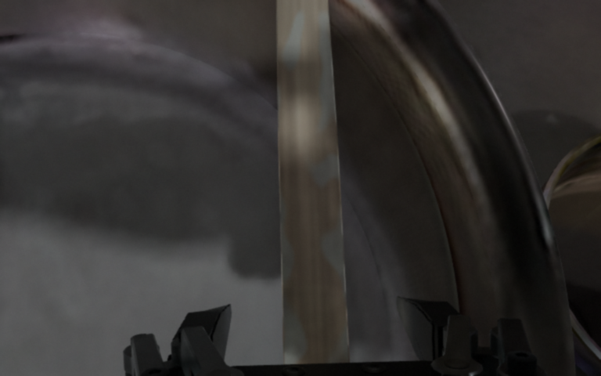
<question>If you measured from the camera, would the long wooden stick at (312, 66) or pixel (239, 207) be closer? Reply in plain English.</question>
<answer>Looking at the long wooden stick at (312, 66) and pixel (239, 207), what sits nearer the lens is the long wooden stick at (312, 66).</answer>
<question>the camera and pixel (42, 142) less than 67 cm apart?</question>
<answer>Yes.</answer>
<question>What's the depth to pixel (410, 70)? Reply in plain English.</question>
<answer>From the viewpoint of this photo, pixel (410, 70) is 25.9 cm away.</answer>
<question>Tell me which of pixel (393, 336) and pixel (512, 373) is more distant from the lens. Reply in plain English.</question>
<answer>Between pixel (393, 336) and pixel (512, 373), the object deeper in the scene is pixel (393, 336).</answer>
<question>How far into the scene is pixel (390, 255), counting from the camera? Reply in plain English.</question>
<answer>The distance between the lens and pixel (390, 255) is 29.9 cm.</answer>
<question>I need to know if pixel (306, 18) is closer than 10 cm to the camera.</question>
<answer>No.</answer>
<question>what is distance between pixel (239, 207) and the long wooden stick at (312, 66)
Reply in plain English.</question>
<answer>Measured point to point, pixel (239, 207) and the long wooden stick at (312, 66) are 12.1 cm apart.</answer>
